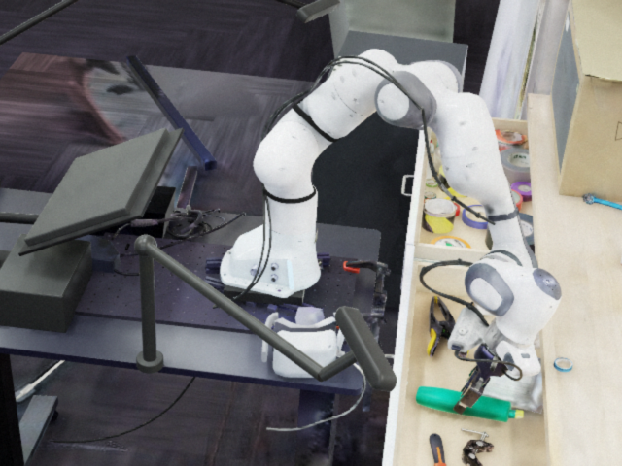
Query: Is it more than 100 centimeters from the camera to the adjustable wrench located at <439, 454>? Reply YES or NO.
Result: YES
Query: Estimate how far from the lens the black yellow spring clamp located at <440, 331> is. [cm] A rough figure will do.
Result: 249
Query: Is the yellow black tape roll located at <443, 220> set back farther from the camera than the green squeeze bottle located at <493, 409>? Reply YES or NO.
Result: YES
Query: Where along the depth axis is the blue cord located at <588, 197>, counting from the camera, in cm? A rough figure will do.
Result: 273
Query: how far away is the surface at <188, 337> from the camera in this shot
[cm] A rough figure will do.
Result: 241
Query: How far off is the green squeeze bottle located at <493, 409> from the black yellow spring clamp located at <440, 331>, in cm? A rough figure will do.
Result: 29
Query: Check: the surface at <259, 296> nearer than 500 centimeters to camera? Reply YES or NO.
Result: YES
